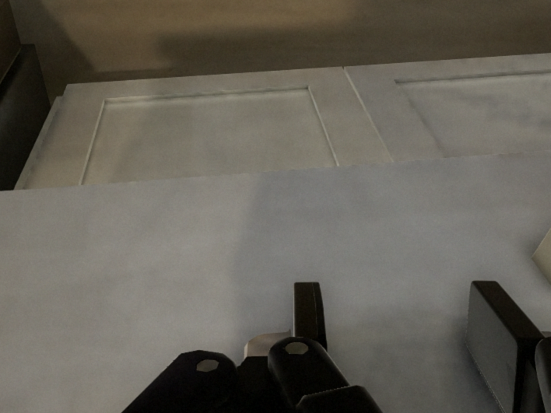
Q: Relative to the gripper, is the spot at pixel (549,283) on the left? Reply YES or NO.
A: NO.
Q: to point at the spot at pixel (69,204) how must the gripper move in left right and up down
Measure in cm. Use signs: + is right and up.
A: [-11.8, 1.3]
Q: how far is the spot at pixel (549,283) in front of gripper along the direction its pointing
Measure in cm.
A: 2.2
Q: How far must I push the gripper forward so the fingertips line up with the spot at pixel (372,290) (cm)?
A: 2.0
